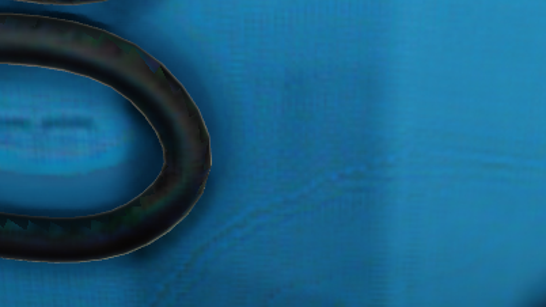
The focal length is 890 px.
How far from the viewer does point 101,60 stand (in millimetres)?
105

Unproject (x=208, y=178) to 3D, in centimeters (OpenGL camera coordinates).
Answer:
(-0.8, -0.3, -11.7)

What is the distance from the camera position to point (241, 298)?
0.12 m

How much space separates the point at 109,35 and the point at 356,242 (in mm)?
42

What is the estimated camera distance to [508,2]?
0.353ft

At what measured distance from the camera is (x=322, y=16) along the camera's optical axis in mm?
109

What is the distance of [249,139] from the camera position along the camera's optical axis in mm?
115

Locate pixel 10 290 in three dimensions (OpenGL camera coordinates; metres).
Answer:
(-0.036, -0.019, -0.124)

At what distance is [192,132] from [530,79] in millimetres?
42

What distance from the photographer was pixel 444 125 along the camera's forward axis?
0.11m

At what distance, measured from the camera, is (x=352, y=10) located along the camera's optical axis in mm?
109

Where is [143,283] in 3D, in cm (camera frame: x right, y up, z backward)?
(-1.8, -1.8, -12.2)

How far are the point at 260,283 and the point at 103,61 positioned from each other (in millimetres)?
37

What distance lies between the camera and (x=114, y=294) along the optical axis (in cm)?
12.3

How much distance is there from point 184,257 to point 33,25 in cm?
3.6

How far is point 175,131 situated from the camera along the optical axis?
0.11 meters

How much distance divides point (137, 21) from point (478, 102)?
0.04m
